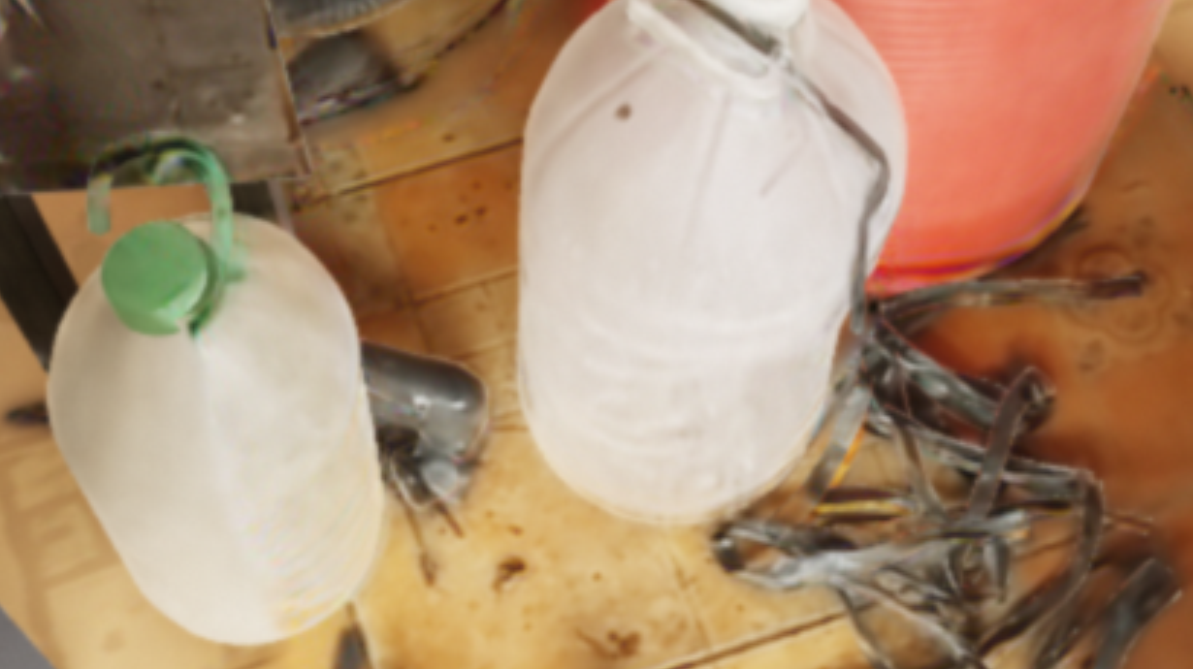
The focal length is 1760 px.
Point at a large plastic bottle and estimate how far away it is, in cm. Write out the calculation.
Pixel: (266, 536)
Edge pixels: (49, 414), (360, 361)
Size in pixels = sqrt((360 - 49)^2 + (414 - 361)^2) = 315 px
Actual size: about 14.2 cm
Distance = focal length * actual size / size in pixels = 1760 * 14.2 / 315 = 79.3 cm
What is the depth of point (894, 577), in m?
0.99
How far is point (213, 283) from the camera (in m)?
0.74
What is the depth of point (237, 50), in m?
0.77
